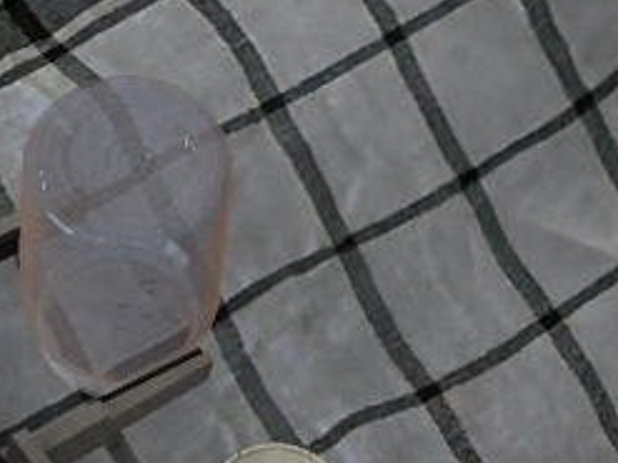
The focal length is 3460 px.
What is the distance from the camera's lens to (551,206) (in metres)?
1.294

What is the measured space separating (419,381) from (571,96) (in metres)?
0.129

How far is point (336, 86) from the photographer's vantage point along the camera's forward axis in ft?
4.278

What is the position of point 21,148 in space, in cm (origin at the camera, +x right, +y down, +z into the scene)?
(-10.8, -3.1, 129.0)

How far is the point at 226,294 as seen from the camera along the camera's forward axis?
1.272 m

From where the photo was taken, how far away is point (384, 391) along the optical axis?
126.3cm

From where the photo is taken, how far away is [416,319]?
4.178ft

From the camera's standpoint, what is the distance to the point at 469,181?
4.247 ft

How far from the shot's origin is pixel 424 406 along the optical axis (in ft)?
4.139

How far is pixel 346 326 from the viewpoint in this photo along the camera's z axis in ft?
4.171

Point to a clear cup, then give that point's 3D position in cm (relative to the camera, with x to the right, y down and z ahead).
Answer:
(143, 284), at (-5.4, 1.7, 113.8)

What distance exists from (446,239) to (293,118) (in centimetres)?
7.3

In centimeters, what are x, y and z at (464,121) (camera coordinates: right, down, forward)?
(5.8, -4.1, 130.2)
